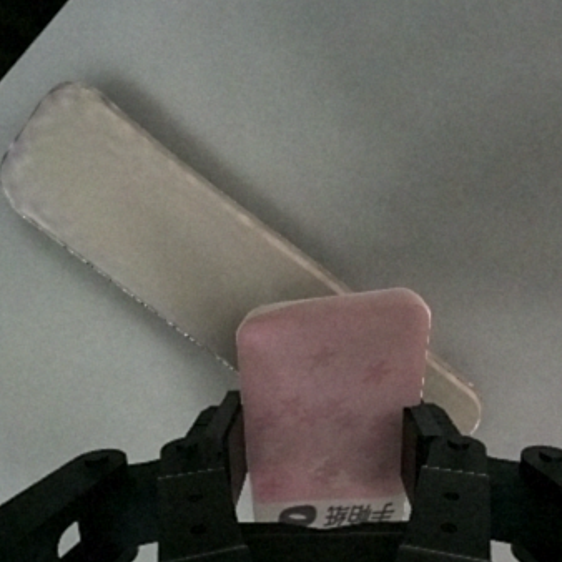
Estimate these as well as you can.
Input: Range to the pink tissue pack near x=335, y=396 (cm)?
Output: 13.1 centimetres
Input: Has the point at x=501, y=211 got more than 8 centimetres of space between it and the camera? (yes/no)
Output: yes
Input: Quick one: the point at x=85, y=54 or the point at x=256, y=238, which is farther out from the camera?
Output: the point at x=85, y=54
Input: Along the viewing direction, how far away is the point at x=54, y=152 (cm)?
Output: 17.2 centimetres
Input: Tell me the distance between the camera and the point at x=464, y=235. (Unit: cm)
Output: 19.3 centimetres
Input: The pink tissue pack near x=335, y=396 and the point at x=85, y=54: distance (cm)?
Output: 15.7 centimetres
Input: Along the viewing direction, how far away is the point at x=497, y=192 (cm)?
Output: 19.0 centimetres
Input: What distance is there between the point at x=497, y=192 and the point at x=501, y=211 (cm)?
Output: 0.8 centimetres
